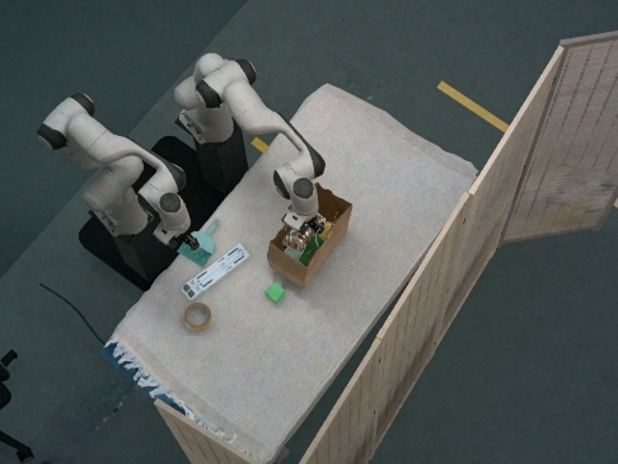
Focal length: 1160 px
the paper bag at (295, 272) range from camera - 4.14 m.
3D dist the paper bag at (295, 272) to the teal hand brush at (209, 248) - 0.40 m.
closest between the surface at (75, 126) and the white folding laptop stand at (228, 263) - The surface at (75, 126).
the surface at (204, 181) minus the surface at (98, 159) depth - 1.33 m.
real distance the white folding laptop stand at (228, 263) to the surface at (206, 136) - 0.52 m.
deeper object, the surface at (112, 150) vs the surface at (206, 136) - The surface at (206, 136).
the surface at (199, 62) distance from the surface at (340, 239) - 0.86 m.
